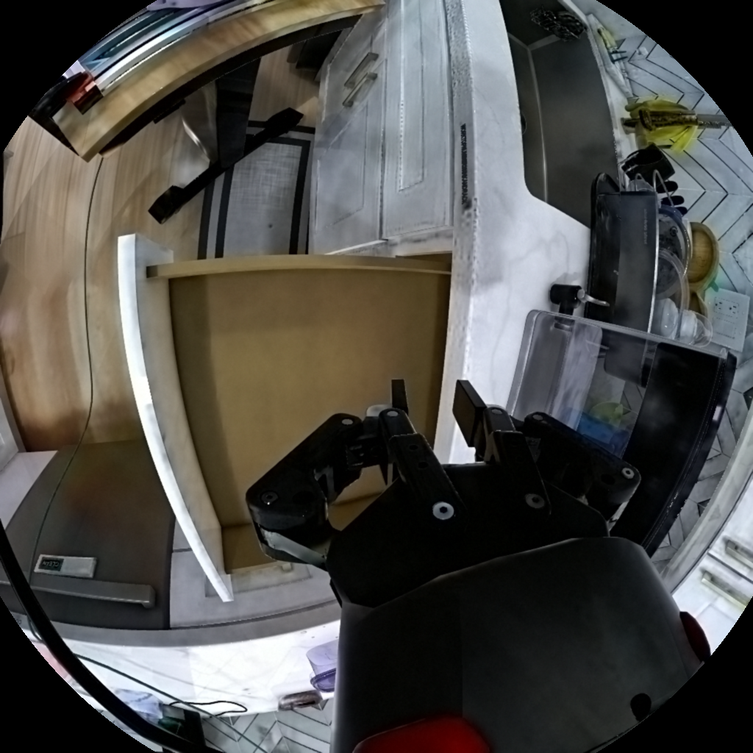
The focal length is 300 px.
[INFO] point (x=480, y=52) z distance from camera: 20 centimeters.
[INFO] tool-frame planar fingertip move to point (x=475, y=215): 7 centimeters to the right / 13 centimeters up.
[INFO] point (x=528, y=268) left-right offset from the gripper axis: 16 centimeters to the right.
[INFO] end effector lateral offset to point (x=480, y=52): 10 centimeters to the right.
